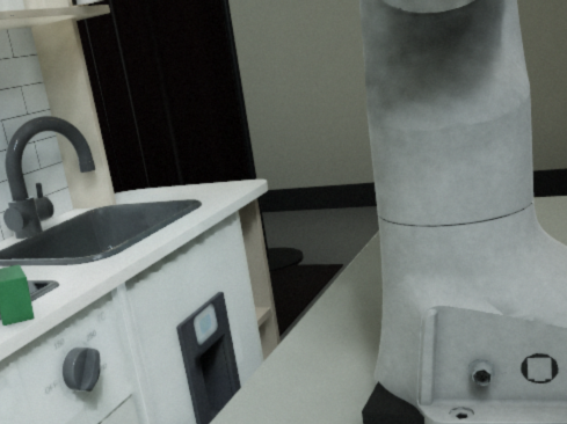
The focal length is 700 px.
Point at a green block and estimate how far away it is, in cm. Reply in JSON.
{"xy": [16, 300], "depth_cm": 57.0}
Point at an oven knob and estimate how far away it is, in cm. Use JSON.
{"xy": [79, 370], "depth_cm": 61.4}
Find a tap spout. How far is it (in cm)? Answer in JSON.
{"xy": [29, 129], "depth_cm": 88.1}
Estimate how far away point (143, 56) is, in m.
2.150
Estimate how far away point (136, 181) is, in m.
2.213
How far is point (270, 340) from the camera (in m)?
1.050
